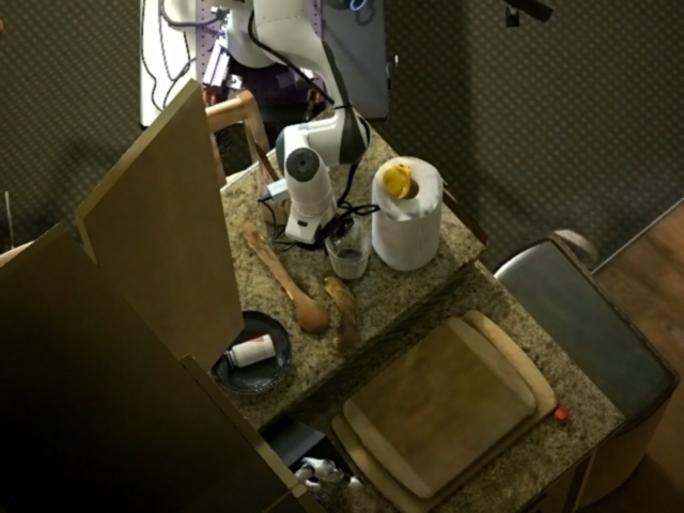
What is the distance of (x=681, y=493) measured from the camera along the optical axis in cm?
527.3

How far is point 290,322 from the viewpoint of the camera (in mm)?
4447

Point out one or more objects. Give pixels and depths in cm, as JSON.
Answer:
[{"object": "wooden spoon", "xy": [310, 319], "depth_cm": 444.1}, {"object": "light cutting board", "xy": [483, 328], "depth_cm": 453.9}, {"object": "wooden cutting board", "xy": [421, 435], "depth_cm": 443.0}, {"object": "brown cabinet", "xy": [203, 382], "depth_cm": 281.6}]

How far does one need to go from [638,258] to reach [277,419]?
1523 millimetres

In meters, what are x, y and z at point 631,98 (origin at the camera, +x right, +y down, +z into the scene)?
(0.809, -0.441, 5.699)

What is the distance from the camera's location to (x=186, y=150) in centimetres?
310.1

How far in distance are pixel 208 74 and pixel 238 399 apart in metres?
0.89

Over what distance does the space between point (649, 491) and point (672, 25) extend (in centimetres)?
137.1

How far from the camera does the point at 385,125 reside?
18.634 ft

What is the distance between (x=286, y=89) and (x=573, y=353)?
933mm

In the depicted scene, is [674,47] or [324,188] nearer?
[324,188]

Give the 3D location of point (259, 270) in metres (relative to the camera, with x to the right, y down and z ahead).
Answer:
(-0.183, 0.032, 4.493)

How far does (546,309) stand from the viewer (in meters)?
4.78

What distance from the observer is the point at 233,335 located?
12.807ft

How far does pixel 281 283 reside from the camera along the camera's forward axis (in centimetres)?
447.3

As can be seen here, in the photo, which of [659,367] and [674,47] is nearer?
[659,367]

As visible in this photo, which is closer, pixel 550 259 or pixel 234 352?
pixel 234 352

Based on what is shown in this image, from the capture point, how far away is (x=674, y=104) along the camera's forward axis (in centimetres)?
569.0
